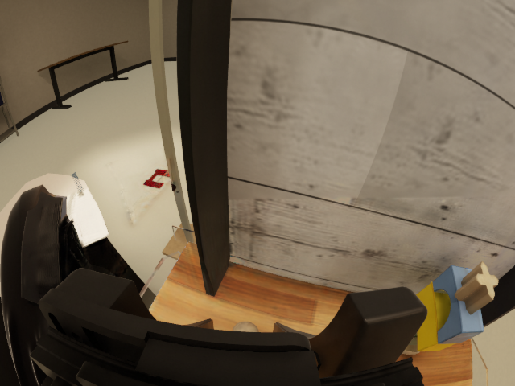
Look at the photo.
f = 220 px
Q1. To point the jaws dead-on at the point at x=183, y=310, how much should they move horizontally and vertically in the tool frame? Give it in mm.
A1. left 64mm, down 41mm

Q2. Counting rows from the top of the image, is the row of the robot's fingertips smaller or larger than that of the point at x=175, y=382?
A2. smaller

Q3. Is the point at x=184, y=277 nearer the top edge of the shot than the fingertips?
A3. yes

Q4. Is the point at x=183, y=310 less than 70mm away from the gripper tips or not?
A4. no

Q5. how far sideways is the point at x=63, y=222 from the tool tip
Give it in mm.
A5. left 337mm

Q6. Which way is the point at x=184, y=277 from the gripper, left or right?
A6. left

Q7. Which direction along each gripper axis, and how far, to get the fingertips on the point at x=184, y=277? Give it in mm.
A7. left 69mm, down 24mm, forward 84mm

